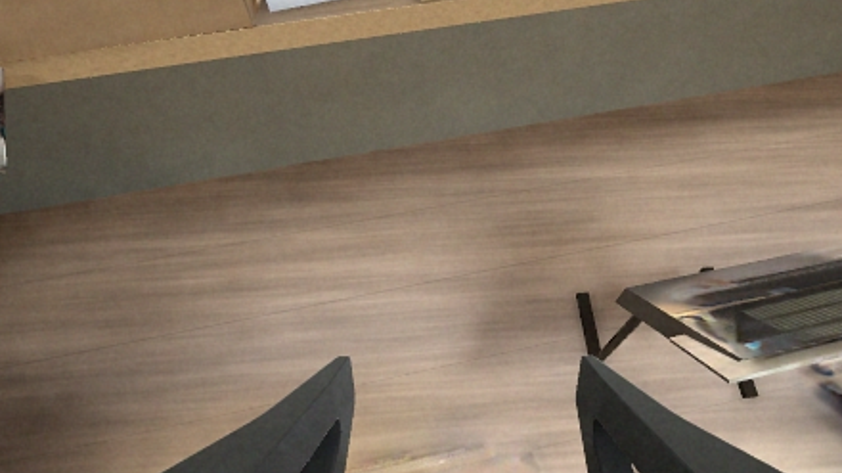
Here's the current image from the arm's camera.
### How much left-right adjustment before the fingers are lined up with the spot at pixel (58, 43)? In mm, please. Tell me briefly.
That's 229 millimetres to the left.

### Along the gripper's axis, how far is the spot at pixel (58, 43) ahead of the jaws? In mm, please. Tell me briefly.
211 millimetres.

